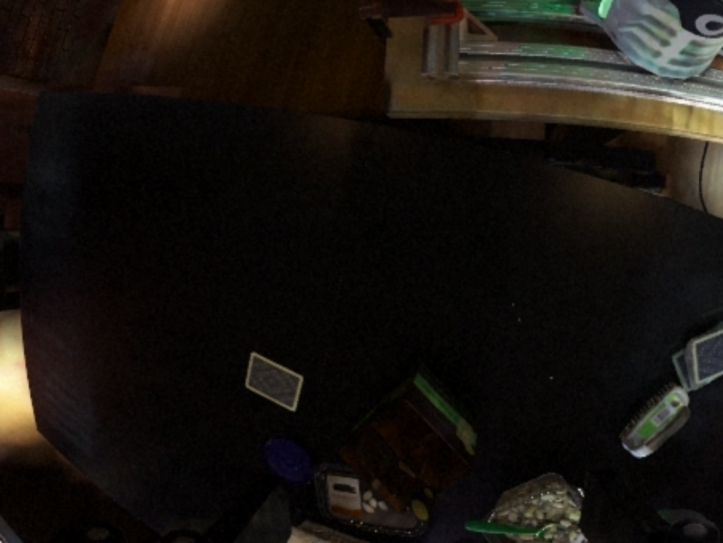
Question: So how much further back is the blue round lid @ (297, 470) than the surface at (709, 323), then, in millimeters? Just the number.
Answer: 207

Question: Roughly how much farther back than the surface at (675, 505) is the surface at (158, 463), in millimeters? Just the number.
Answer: 298

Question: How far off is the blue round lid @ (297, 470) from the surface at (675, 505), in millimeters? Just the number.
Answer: 598

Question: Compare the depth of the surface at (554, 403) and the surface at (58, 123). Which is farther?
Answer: surface at (58, 123)

